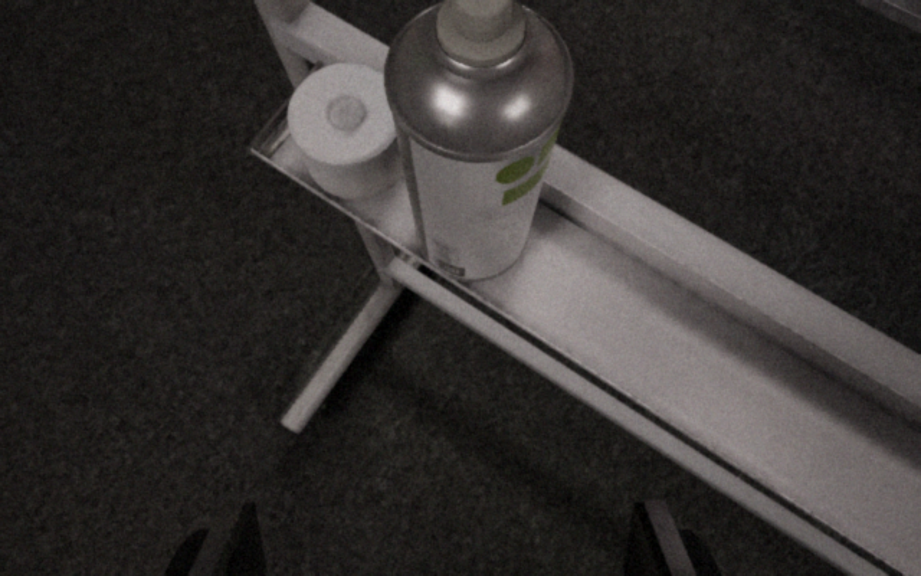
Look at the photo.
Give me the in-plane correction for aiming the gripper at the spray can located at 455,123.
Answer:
Right by 0.2 centimeters, then up by 8.5 centimeters
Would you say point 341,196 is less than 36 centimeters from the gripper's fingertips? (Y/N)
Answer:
Y
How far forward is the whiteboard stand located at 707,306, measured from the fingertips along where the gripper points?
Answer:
~18.0 centimeters
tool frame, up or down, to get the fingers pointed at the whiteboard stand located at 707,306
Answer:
Down
